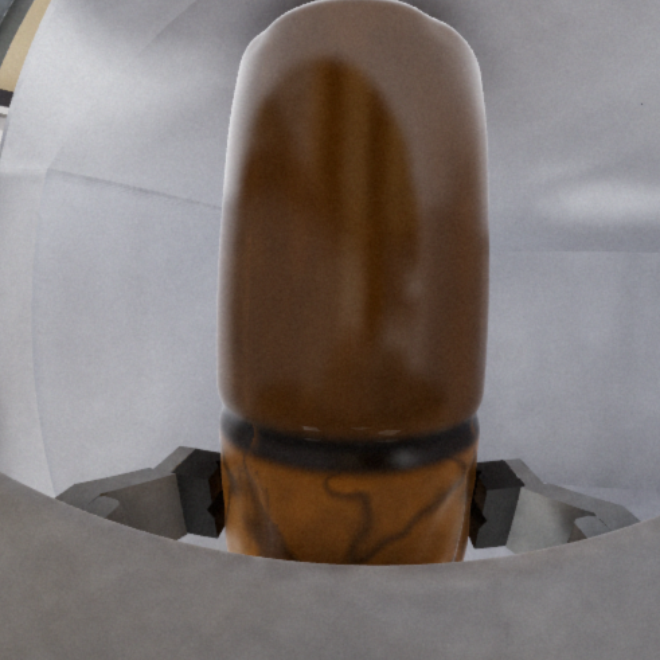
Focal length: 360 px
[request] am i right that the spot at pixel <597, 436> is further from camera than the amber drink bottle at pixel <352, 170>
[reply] yes
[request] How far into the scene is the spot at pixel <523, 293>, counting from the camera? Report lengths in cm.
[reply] approx. 40.2 centimetres
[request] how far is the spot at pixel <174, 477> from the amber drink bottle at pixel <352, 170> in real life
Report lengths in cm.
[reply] approx. 7.3 centimetres
